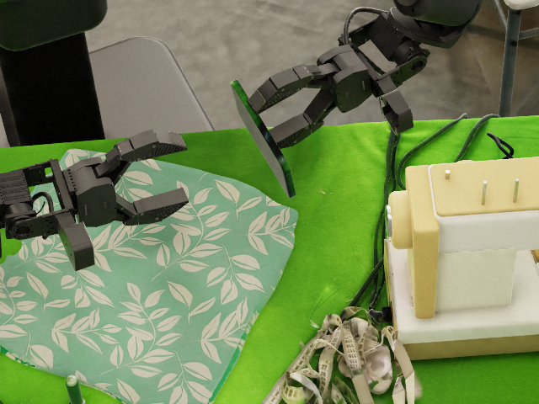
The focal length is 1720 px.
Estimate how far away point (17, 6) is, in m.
2.470
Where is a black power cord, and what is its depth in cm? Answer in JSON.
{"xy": [390, 145], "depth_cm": 260.9}
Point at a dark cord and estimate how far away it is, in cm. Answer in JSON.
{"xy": [367, 280], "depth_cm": 245.6}
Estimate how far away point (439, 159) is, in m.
2.597
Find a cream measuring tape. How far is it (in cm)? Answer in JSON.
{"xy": [355, 340], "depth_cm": 240.0}
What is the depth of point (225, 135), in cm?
264.3
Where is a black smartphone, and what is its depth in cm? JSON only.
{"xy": [284, 178], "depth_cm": 236.6}
